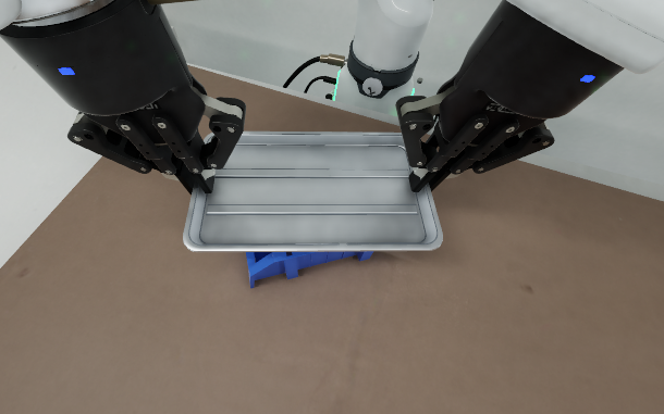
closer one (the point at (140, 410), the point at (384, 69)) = the point at (140, 410)
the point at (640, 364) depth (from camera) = 33.7 centimeters
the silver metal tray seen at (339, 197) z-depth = 29.4 centimeters
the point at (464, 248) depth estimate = 38.3 centimeters
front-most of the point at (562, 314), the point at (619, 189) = the point at (562, 314)
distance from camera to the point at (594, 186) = 45.3 centimeters
